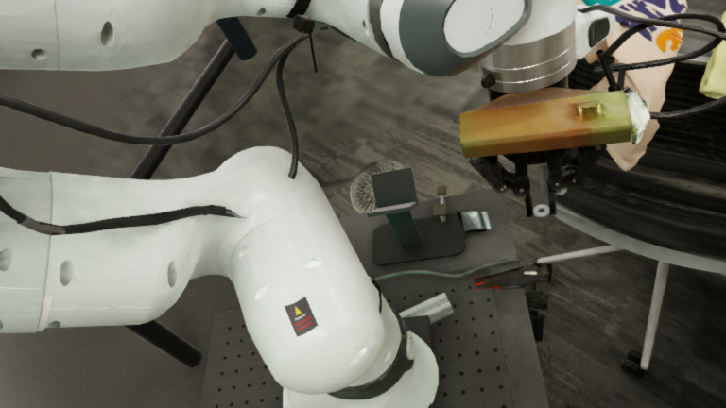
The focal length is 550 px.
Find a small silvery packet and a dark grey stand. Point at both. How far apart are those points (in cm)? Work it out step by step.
Small silvery packet: at (466, 218), depth ≈ 90.9 cm
Dark grey stand: at (441, 231), depth ≈ 91.0 cm
Gap across the image ≈ 4.6 cm
Depth gap = 91.0 − 90.9 = 0.1 cm
Straight-line distance = √(gap across the image² + depth gap²) = √(4.6² + 0.1²) = 4.6 cm
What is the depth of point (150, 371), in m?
0.932
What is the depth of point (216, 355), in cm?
88.8
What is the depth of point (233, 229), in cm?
45.6
